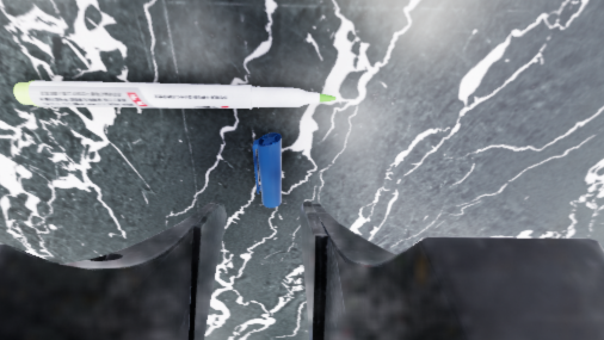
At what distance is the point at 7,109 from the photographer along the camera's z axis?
0.134 m

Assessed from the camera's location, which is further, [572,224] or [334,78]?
[572,224]

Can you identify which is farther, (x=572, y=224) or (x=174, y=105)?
(x=572, y=224)

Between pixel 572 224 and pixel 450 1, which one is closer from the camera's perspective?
pixel 450 1

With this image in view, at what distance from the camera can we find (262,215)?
0.594ft

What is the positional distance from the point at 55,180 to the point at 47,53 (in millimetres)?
73

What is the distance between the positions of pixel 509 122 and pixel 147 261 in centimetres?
16.6

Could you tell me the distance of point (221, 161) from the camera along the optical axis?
15.7 centimetres

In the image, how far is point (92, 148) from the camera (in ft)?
0.487

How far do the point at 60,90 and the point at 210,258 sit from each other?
9.4 cm

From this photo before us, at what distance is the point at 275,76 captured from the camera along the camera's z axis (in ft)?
0.435

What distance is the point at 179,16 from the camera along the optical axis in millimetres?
117

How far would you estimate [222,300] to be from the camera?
0.773 feet

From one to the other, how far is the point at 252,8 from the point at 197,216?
83 millimetres

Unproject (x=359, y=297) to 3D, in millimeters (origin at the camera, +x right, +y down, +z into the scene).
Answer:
(12, 27, 62)

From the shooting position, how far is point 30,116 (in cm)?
13.7

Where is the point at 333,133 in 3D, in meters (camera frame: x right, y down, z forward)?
(0.015, -0.018, 0.150)
